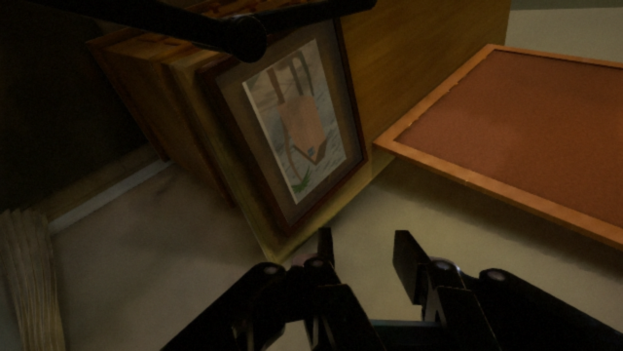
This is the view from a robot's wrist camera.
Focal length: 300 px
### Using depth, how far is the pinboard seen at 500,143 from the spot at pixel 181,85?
74 cm

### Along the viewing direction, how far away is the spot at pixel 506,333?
12 cm

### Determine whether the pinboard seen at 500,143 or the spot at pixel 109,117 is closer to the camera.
the pinboard seen at 500,143

